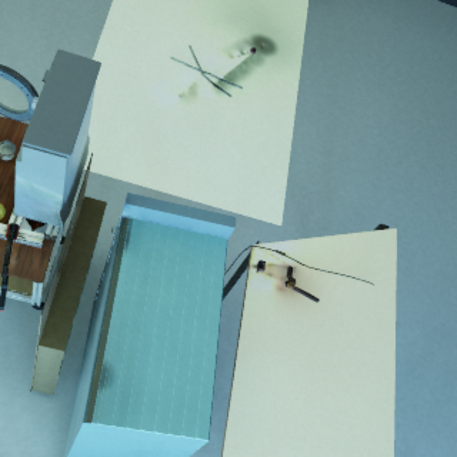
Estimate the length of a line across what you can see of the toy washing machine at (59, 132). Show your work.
Real span ≈ 57.3 cm
Edges: (32, 219), (83, 57)
Span in the image = √((83 - 32)² + (219 - 57)²) = 170 px
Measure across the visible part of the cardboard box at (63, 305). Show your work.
Real span ≈ 81.4 cm
Edges: (39, 391), (94, 198)
Span in the image = √((94 - 39)² + (391 - 198)²) = 201 px
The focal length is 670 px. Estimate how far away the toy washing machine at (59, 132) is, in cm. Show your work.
Depth = focal length × real span / span in the image = 670 × 57.3 / 170 = 225.8 cm
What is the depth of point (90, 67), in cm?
212.3
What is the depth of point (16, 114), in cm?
236.6
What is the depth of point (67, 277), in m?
2.44
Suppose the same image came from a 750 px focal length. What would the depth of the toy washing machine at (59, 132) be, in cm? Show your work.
Depth = focal length × real span / span in the image = 750 × 57.3 / 170 = 252.8 cm
